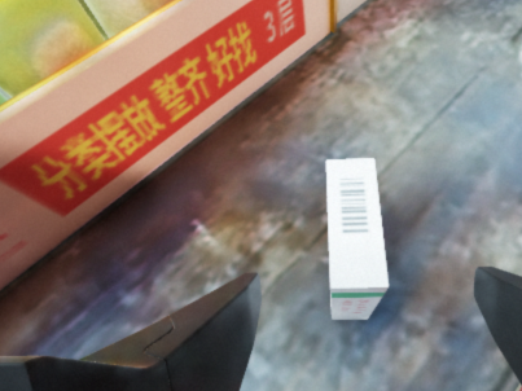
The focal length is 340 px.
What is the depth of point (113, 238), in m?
0.216
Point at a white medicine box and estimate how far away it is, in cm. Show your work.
Position in the image: (356, 232)
Endpoints: (329, 240), (383, 237)
Span in the image = √((383 − 329)² + (240 − 237)²) = 54 px
Physical span ≈ 1.9 cm
Depth = focal length × physical span ÷ span in the image = 340 × 1.9 ÷ 54 = 12.0 cm
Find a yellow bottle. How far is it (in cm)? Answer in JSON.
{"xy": [23, 9], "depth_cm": 14.2}
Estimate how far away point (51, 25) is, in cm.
15.0
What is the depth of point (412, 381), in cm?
16.8
